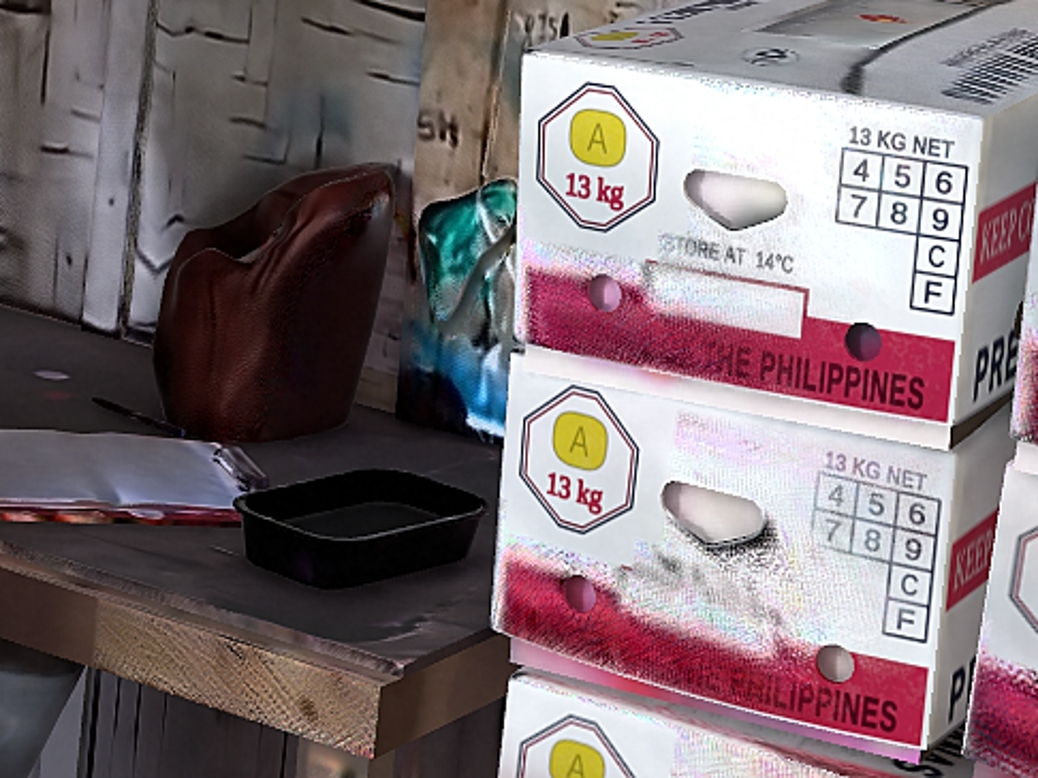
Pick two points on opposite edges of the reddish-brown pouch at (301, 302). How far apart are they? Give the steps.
Actual size ≈ 19.5 cm
Opposite edges: (166, 275), (375, 317)
Apparent size = sqrt((375 - 166)^2 + (317 - 275)^2) = 213 px
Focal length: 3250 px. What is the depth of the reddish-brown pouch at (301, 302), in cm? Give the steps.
Distance from the camera = focal length * actual size / apparent size = 3250 * 19.5 / 213 = 297.5 cm
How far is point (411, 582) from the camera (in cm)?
257.3
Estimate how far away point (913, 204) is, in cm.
219.9
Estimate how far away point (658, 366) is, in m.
2.304
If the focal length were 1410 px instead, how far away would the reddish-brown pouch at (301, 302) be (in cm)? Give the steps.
Distance from the camera = focal length * actual size / apparent size = 1410 * 19.5 / 213 = 129.1 cm
